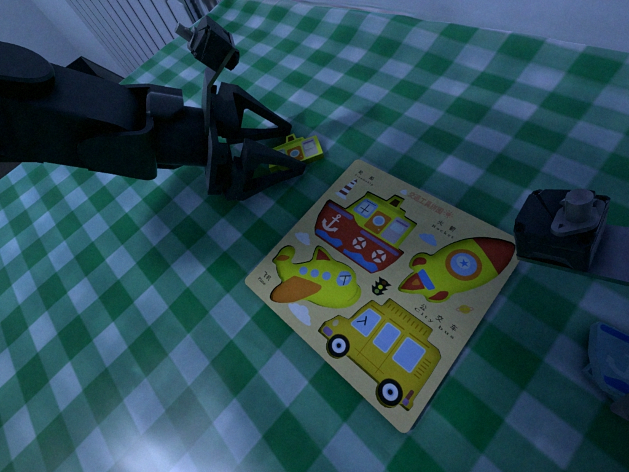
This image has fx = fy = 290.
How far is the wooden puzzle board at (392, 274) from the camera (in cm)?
25.2
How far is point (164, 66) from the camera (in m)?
0.513
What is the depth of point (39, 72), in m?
0.206
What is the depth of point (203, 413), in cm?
23.5
